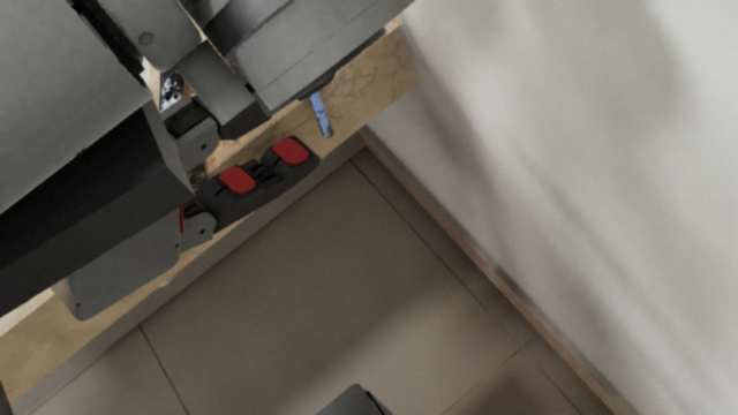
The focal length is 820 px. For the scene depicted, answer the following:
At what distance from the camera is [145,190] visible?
353 millimetres

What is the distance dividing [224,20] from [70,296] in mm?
459

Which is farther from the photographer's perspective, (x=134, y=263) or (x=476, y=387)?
(x=476, y=387)

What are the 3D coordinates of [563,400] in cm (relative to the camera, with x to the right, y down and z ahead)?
(33.8, 33.6, 142.4)

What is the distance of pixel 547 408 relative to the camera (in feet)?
4.68

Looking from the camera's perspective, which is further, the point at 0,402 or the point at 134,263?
the point at 134,263

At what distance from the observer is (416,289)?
1616mm

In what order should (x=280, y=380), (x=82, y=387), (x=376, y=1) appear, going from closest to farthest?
(x=376, y=1)
(x=280, y=380)
(x=82, y=387)

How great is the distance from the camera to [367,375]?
156.1cm

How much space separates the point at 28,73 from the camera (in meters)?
0.30

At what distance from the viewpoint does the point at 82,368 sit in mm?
1776

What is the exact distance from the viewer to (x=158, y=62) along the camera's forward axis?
333mm

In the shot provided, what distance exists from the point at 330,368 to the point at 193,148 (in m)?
0.97

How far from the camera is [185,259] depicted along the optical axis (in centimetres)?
95.4

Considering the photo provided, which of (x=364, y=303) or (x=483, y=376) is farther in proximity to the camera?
(x=364, y=303)

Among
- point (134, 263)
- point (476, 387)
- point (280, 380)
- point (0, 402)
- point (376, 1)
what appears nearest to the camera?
point (376, 1)

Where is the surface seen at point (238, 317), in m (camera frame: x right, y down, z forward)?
(-0.274, 0.231, 1.715)

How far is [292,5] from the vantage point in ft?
1.04

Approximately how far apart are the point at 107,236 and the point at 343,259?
52.92 inches

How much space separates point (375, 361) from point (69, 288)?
0.94m

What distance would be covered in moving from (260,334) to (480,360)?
46.2 centimetres

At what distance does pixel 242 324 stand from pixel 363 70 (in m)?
0.92

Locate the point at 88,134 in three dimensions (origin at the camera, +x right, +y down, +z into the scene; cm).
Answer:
(-11.4, -3.0, 33.2)
